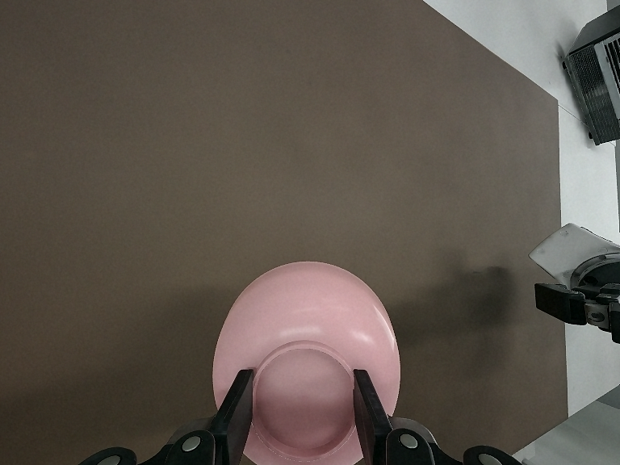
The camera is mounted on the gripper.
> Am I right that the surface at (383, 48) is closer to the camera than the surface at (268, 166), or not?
No.
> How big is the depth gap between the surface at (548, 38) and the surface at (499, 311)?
The surface at (548, 38) is farther by 17.3 cm.
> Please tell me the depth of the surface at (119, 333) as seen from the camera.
Approximately 19.4 cm.
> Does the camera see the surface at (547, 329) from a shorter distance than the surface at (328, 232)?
No.
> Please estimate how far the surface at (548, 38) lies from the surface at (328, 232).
I'd say 86.1 cm.
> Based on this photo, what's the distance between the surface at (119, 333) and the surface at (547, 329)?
Looks like 78.2 cm.
